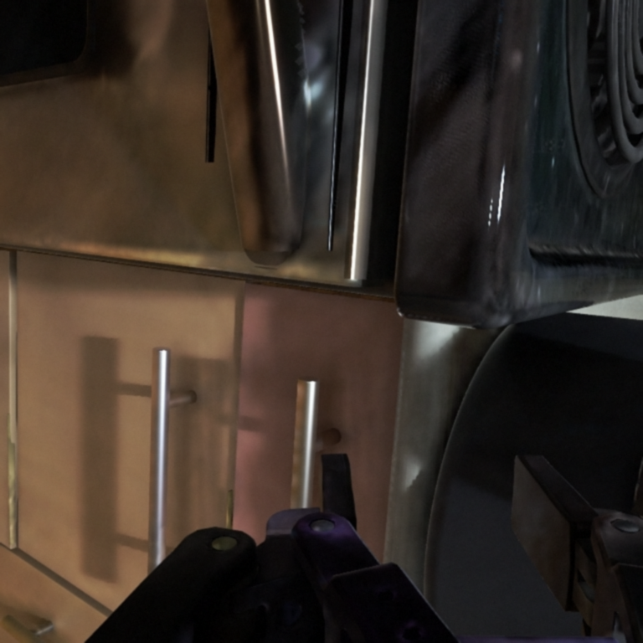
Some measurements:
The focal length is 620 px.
Prompt: I need to know: is the spot at x=246, y=422 nearer the camera than the spot at x=70, y=118 is? Return a boolean.
Response: False

Prompt: I need to know: is the spot at x=156, y=215 nearer the camera than the spot at x=244, y=160 is? Return a boolean.
Response: False

Prompt: I need to know: is the spot at x=311, y=275 nearer the camera than the spot at x=355, y=388 is? Return a boolean.
Response: True

Prompt: Is the spot at x=298, y=113 less than 51 cm away from where the picture was taken? Return a boolean.
Response: True

Prompt: In three-dimensional space, how far apart are the spot at x=246, y=422 and the spot at x=156, y=215 (centimeters)?
Response: Approximately 18.3 cm

